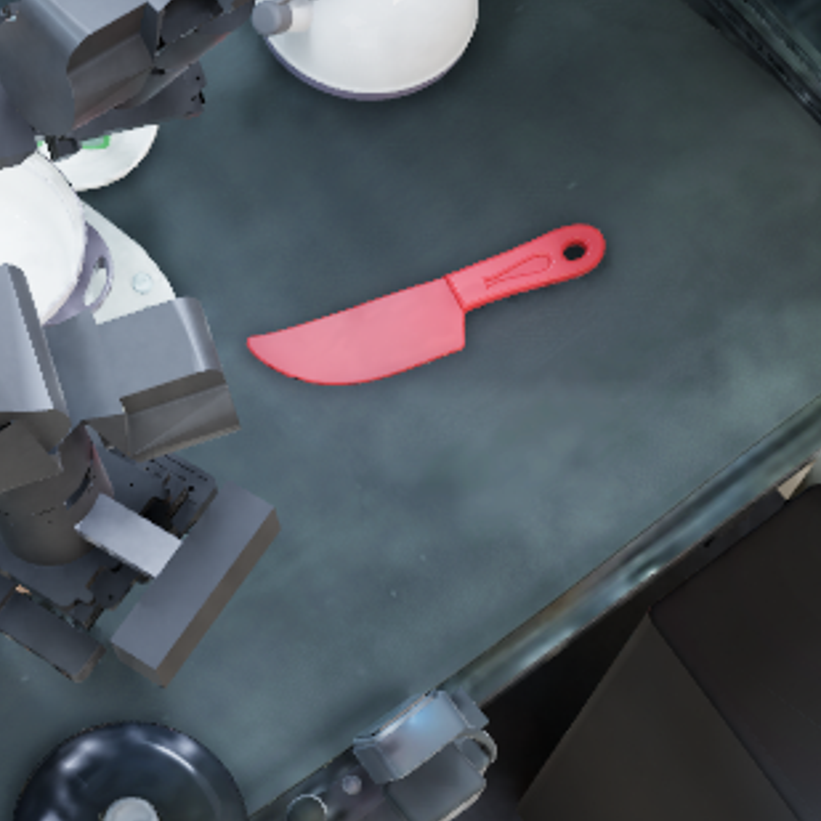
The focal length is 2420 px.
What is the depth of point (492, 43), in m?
1.360
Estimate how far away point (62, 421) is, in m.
0.958
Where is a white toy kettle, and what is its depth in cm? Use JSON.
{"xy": [431, 27], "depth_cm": 130.6}
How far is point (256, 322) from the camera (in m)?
1.294
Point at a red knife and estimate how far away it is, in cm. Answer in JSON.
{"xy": [394, 349], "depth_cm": 128.8}
